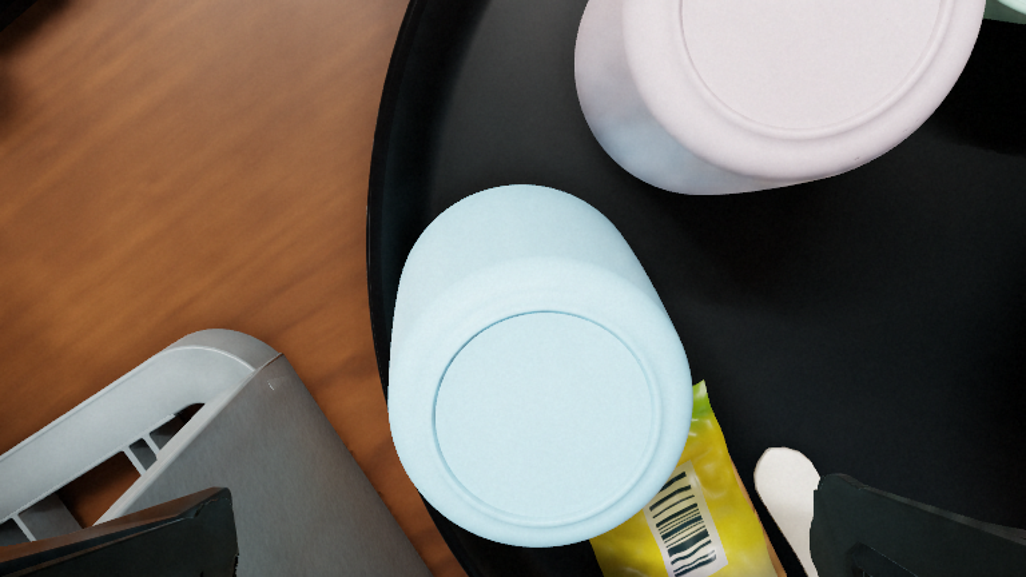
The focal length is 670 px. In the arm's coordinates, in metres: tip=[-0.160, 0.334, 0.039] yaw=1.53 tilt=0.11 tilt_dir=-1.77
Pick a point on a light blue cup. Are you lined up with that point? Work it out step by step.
Light blue cup: pixel (569, 325)
Going straight down, the gripper lands at: (537, 454)
Error right in the picture ≈ 0.005 m
Error up in the picture ≈ 0.023 m
Picture right, in the arm's axes = (cos(yaw), sin(yaw)) = (cos(1.53), sin(1.53)) = (0.041, 0.999)
Picture up, in the arm's axes = (-sin(yaw), cos(yaw)) = (-0.999, 0.041)
Move = error right × picture right + error up × picture up = 0.005 × (0.041, 0.999) + 0.023 × (-0.999, 0.041) = (-0.023, 0.006) m
New position = tip + move = (-0.160, 0.334) + (-0.023, 0.006) = (-0.183, 0.340) m
Distance to move = √((-0.023)² + 0.006²) = 0.024 m
Lined up (within 0.02 m)? 0.024 ≥ 0.02, so no
